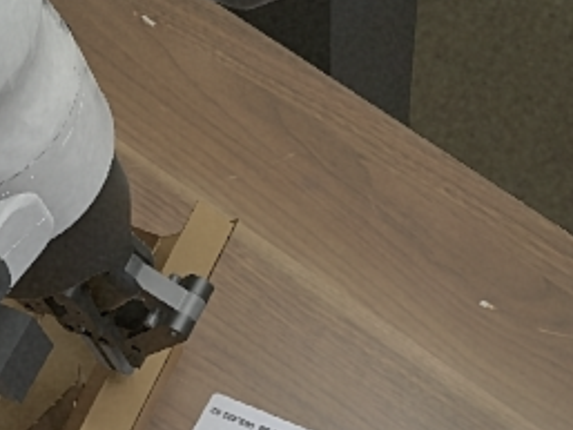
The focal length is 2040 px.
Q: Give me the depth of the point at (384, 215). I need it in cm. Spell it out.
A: One hundred twenty centimetres
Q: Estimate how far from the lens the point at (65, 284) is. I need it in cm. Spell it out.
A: Seventy-seven centimetres
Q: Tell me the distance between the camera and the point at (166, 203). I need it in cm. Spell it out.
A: One hundred twenty centimetres
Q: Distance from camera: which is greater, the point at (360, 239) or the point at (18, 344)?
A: The point at (360, 239)
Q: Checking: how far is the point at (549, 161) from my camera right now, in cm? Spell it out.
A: Two hundred seventeen centimetres
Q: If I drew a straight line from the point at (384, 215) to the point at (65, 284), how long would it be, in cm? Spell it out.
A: Forty-five centimetres
